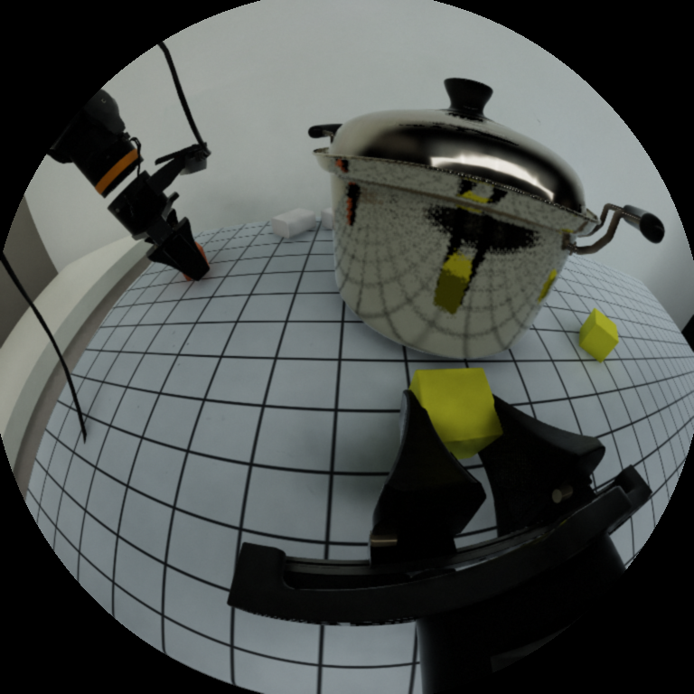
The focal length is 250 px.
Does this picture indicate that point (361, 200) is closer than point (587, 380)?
Yes

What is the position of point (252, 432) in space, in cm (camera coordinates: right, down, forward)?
(-5.7, 5.1, 13.5)

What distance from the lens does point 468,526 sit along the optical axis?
9.5 cm

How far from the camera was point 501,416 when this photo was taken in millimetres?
83

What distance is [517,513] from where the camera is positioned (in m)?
0.060

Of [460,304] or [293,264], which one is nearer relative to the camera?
[460,304]

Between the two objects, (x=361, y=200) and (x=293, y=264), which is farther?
(x=293, y=264)

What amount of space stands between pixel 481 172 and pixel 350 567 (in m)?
0.142

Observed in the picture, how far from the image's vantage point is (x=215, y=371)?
165mm

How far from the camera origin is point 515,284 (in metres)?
0.108

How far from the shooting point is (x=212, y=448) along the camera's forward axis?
0.415 feet

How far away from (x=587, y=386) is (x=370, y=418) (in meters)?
0.202

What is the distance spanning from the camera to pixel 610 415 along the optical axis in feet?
0.396

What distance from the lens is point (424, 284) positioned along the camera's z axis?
125mm

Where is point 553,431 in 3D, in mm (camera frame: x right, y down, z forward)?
(73, 30, 61)

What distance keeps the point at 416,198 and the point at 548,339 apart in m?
0.193

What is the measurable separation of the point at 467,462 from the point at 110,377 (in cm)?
30.2
